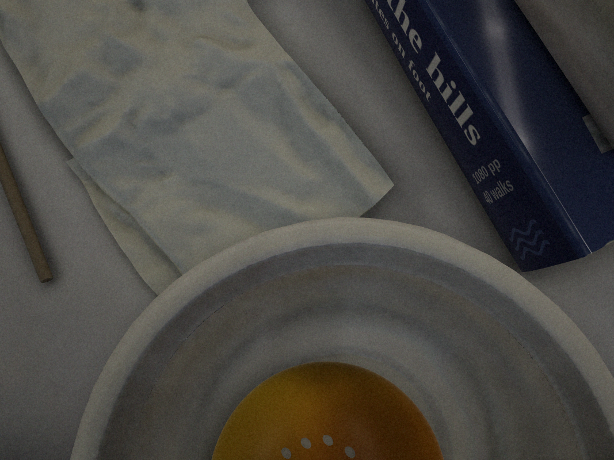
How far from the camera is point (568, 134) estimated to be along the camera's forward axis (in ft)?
0.530

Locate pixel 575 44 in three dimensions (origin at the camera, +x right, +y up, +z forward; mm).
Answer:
(80, 55, 151)

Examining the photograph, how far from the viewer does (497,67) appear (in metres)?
0.165

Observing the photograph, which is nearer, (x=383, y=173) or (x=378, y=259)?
(x=378, y=259)

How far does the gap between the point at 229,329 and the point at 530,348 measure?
0.094 meters

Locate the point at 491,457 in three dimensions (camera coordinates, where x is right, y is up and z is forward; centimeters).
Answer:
(6.5, -8.0, 17.8)

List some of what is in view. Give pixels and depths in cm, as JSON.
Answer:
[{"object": "wooden stick", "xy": [37, 259], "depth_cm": 19.9}]

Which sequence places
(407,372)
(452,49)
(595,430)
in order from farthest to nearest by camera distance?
(407,372)
(452,49)
(595,430)

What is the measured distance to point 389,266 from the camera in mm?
151

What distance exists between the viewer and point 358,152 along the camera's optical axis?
7.34 inches

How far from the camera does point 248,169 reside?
0.643ft

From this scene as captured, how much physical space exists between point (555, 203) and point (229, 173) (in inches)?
4.54

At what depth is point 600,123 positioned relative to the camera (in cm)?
15.8

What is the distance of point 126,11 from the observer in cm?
20.1

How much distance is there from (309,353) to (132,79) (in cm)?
12.6

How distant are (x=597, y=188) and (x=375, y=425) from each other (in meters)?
0.100

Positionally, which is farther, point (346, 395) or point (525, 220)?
point (525, 220)

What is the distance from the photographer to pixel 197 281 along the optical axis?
14.0cm
